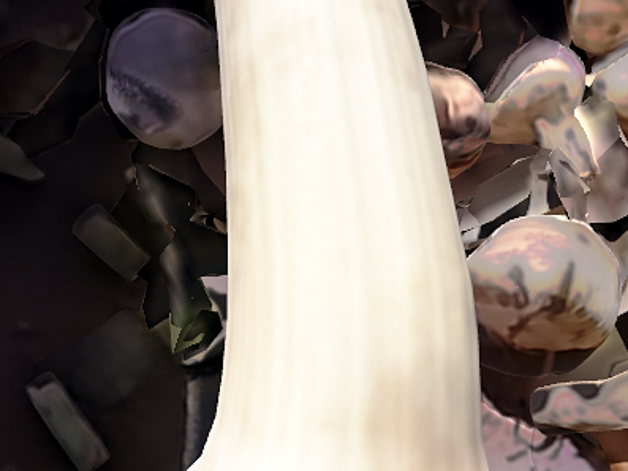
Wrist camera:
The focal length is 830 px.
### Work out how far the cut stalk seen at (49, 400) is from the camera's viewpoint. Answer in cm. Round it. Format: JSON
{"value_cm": 33}

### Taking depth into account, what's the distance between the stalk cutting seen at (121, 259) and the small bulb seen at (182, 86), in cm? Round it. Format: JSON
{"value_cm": 8}

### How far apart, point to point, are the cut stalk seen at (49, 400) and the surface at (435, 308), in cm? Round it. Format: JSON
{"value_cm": 29}

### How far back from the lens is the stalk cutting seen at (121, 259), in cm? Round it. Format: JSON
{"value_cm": 34}

